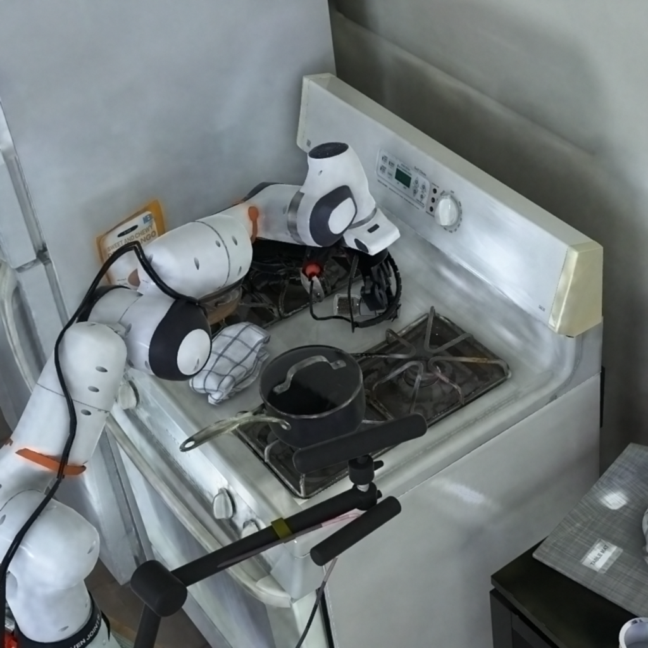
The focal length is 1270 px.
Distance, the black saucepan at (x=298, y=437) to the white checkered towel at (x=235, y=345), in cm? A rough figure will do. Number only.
28

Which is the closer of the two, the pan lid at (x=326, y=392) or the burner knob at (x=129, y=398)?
pan lid

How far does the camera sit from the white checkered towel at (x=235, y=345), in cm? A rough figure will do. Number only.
223

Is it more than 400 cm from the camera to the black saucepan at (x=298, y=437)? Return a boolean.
false

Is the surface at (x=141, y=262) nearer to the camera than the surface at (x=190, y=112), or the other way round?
surface at (x=141, y=262)

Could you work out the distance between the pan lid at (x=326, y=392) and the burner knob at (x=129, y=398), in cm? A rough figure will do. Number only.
49

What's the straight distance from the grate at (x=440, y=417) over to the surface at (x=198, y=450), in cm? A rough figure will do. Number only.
42

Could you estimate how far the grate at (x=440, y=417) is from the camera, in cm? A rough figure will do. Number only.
212

